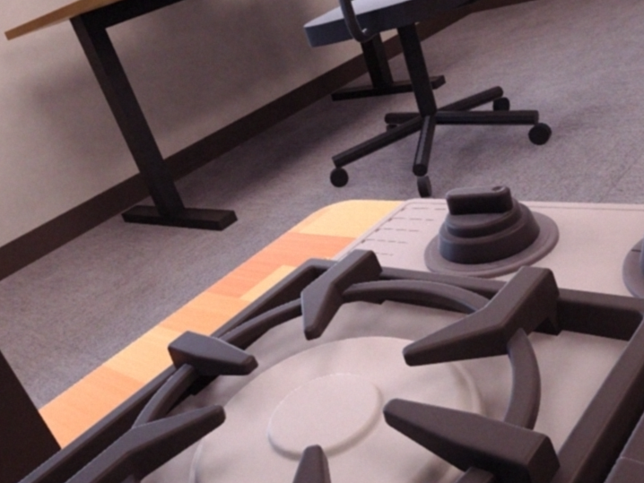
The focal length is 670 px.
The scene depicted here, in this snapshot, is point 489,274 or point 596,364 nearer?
point 596,364

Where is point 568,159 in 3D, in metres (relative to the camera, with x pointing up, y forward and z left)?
(0.207, 1.663, -0.617)

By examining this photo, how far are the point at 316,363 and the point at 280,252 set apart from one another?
13.8 centimetres

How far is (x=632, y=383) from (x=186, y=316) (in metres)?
0.202

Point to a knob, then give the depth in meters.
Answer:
(488,228), 0.227 meters

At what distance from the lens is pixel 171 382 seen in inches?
7.94

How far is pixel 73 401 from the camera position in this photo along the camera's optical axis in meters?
0.265

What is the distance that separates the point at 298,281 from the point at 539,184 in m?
1.445

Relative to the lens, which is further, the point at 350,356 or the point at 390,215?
the point at 390,215

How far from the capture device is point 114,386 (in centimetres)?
26.5

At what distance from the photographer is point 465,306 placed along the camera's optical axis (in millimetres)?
189

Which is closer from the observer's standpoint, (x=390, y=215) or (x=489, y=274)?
(x=489, y=274)

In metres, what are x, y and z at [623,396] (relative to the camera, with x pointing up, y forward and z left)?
(-0.034, 0.144, -0.065)

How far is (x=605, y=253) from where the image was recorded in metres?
0.214

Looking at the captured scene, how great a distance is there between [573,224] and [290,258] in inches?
5.34

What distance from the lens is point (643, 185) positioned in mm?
1411

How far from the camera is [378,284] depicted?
0.705 feet

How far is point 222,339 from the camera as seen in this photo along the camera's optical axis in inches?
8.49
